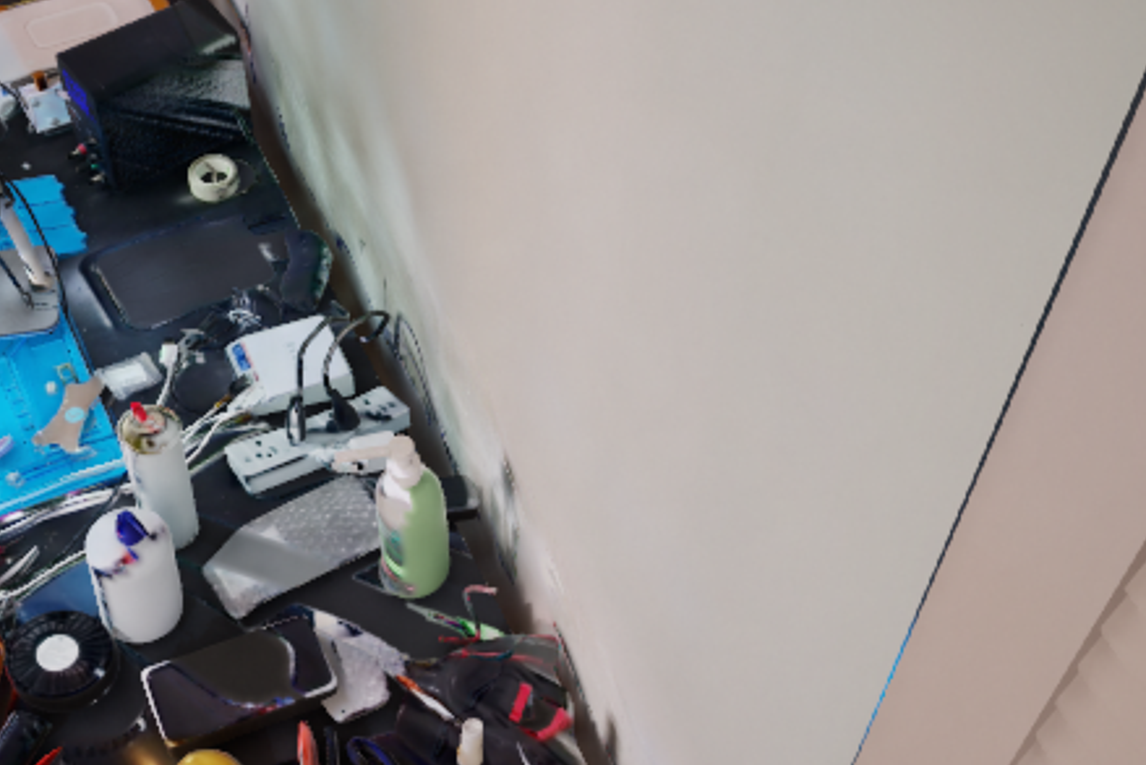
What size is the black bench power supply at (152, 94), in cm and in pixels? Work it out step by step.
Actual size: about 20.7 cm
Edges: (73, 128), (242, 57)
Apparent size = sqrt((242 - 73)^2 + (128 - 57)^2) = 183 px
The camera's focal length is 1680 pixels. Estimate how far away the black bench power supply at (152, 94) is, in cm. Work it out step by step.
Distance = focal length * actual size / apparent size = 1680 * 20.7 / 183 = 190.0 cm
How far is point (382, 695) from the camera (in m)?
1.523
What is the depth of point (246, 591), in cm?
158.4
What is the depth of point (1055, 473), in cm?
69.5
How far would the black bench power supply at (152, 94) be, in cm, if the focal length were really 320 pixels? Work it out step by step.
Distance = focal length * actual size / apparent size = 320 * 20.7 / 183 = 36.2 cm
